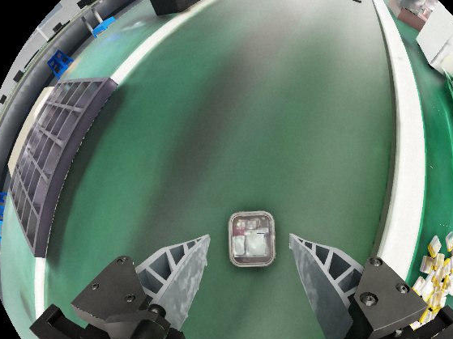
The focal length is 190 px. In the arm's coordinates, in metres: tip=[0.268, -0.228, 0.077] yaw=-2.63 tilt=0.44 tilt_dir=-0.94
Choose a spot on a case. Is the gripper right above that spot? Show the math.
Case: at (245, 237)
Where the gripper would land: (250, 244)
Offset right in the image ≈ -0.005 m
Offset up in the image ≈ 0.006 m
Image right, in the arm's axes = (cos(yaw), sin(yaw)) = (cos(-2.63), sin(-2.63)) = (-0.872, -0.490)
Image up, in the arm's axes = (-sin(yaw), cos(yaw)) = (0.490, -0.872)
Move = offset right × image right + offset up × image up = -0.005 × (-0.872, -0.490) + 0.006 × (0.490, -0.872) = (0.007, -0.003) m
New position = tip + move = (0.268, -0.228) + (0.007, -0.003) = (0.275, -0.231) m
Length of the move = √(0.007² + (-0.003)²) = 0.008 m
Lined up (within 0.02 m)? 0.008 < 0.02, so yes
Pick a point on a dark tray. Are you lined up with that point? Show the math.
Dark tray: at (68, 132)
Where the gripper would land: (250, 244)
Offset right in the image ≈ -0.285 m
Offset up in the image ≈ 0.145 m
Image right, in the arm's axes = (cos(yaw), sin(yaw)) = (cos(-2.63), sin(-2.63)) = (-0.872, -0.490)
Image up, in the arm's axes = (-sin(yaw), cos(yaw)) = (0.490, -0.872)
Move = offset right × image right + offset up × image up = -0.285 × (-0.872, -0.490) + 0.145 × (0.490, -0.872) = (0.320, 0.013) m
New position = tip + move = (0.268, -0.228) + (0.320, 0.013) = (0.588, -0.215) m
Length of the move = √(0.320² + 0.013²) = 0.320 m
Lined up (within 0.02 m)? 0.320 ≥ 0.02, so no
